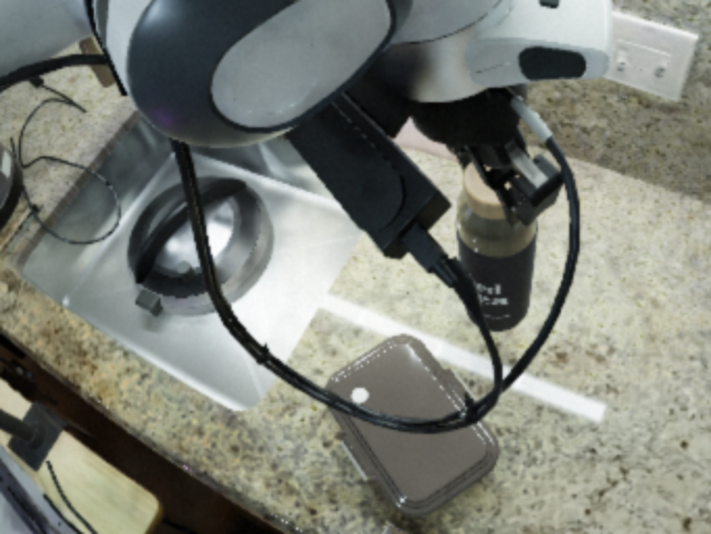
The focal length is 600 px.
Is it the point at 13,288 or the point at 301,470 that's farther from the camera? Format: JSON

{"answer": "point at 13,288"}

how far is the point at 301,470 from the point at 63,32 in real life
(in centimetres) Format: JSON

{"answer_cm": 54.1}

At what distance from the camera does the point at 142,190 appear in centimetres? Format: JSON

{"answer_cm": 110.5}

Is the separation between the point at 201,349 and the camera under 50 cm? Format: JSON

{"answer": false}

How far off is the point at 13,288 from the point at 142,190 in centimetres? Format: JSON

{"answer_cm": 33.7}

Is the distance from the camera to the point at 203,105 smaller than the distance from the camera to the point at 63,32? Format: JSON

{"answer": true}

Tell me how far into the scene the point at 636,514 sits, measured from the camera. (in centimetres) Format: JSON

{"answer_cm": 57.7}

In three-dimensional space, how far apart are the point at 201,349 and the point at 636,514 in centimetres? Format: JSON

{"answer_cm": 66.7}

